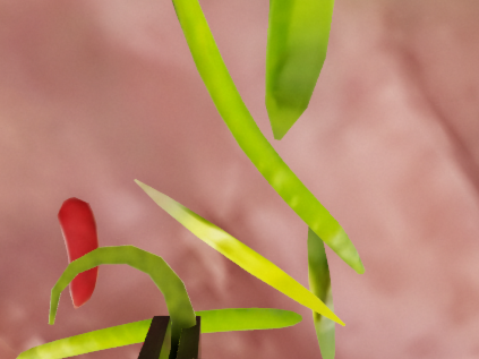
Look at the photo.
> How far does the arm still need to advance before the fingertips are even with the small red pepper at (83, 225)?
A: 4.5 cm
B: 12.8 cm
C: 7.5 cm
A
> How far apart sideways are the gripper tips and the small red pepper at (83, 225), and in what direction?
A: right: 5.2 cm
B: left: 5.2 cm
B
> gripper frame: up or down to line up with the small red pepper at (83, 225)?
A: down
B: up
B
